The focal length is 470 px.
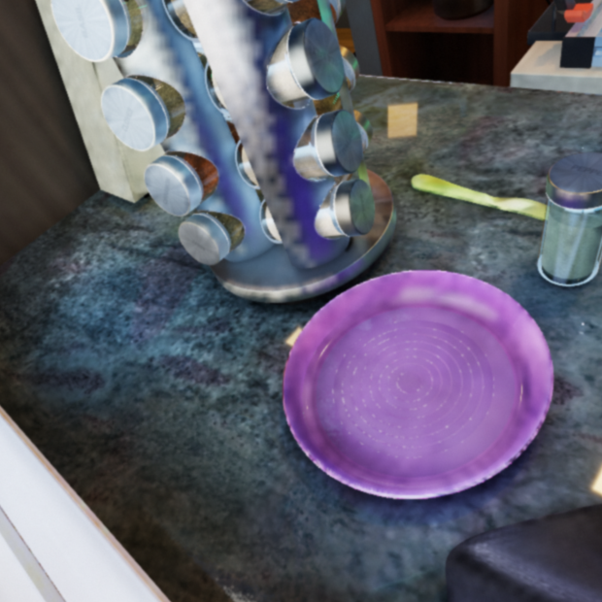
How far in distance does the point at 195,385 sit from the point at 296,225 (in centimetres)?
16.0

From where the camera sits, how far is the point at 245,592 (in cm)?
28.3

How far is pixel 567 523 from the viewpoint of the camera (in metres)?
0.237

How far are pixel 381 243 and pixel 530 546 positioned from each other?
0.878ft

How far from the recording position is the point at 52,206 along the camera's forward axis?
0.668 meters

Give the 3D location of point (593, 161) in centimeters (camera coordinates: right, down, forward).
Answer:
(19.4, -9.2, 30.8)

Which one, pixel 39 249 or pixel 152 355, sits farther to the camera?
pixel 39 249

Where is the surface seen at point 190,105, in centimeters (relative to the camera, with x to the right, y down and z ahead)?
(-7.7, -13.8, 34.9)

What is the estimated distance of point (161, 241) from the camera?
0.569 m

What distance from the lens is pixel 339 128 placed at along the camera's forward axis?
334mm

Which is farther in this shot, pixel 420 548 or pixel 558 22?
pixel 558 22

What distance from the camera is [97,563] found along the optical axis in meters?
0.243

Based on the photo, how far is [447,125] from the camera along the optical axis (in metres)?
0.553

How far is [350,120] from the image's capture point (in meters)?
0.345

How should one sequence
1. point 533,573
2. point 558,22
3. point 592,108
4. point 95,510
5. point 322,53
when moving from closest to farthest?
point 533,573, point 322,53, point 95,510, point 592,108, point 558,22

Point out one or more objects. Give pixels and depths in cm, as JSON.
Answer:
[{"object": "spice jar", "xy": [129, 98], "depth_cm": 32.1}, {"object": "purple plastic plate", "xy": [453, 368], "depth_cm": 33.8}]

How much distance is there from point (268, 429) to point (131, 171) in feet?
1.331

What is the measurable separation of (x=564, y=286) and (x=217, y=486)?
0.303 metres
